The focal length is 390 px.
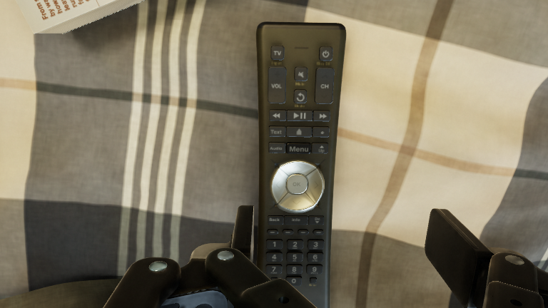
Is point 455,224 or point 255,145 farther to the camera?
point 255,145

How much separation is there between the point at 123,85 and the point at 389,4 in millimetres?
175

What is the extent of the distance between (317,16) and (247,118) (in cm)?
7.7

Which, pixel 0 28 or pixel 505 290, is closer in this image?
pixel 505 290

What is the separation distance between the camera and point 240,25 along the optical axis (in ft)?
0.79

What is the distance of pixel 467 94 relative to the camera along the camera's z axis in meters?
0.24

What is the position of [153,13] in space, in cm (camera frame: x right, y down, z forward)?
(-7.6, -8.8, 24.5)

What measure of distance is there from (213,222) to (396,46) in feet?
0.53

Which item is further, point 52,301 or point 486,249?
point 52,301

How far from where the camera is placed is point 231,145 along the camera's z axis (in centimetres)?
25.8

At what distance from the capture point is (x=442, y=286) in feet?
0.97

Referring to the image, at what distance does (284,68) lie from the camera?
0.22 metres

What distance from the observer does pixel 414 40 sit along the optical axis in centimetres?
23.6

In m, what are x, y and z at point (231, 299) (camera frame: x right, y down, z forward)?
(-0.011, 0.037, 0.100)

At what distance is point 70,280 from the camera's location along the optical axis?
271 millimetres

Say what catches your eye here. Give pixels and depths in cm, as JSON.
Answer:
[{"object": "black remote", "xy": [304, 229], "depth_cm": 24.6}]

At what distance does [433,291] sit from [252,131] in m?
0.18

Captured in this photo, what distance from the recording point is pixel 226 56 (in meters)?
0.24
